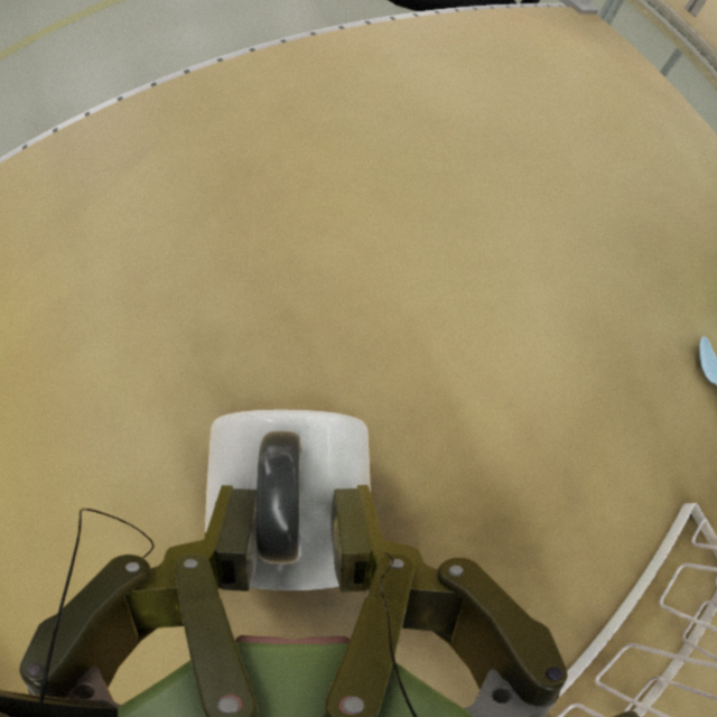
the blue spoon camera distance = 288 mm
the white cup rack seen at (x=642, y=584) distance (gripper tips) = 321 mm
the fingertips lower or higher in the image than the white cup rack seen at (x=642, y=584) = Higher
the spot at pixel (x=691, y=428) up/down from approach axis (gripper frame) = Down: 36 mm
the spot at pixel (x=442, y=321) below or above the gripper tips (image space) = Above
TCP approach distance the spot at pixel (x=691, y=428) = 90 mm
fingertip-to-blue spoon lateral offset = Right: 414 mm
